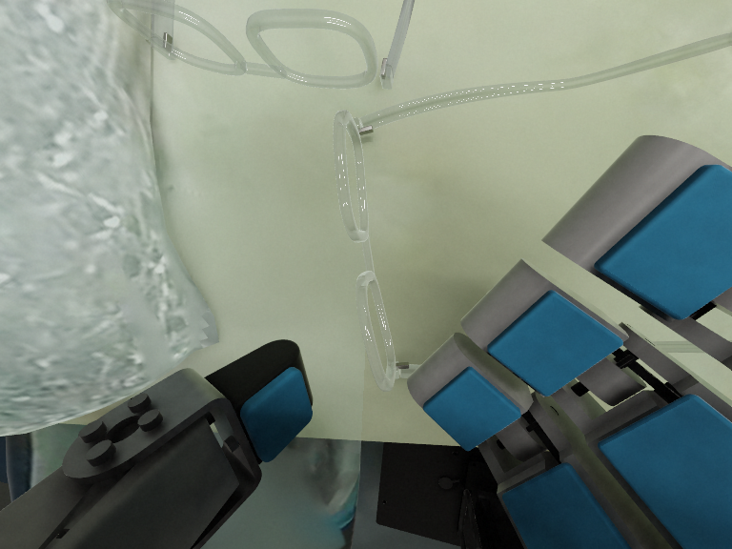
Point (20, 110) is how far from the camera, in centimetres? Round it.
12 cm
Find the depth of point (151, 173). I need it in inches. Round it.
6 in
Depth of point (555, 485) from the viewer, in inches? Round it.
3 in
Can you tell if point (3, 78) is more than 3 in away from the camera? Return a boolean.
true
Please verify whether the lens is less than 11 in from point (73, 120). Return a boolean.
true
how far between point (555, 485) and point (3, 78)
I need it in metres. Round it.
0.25 m
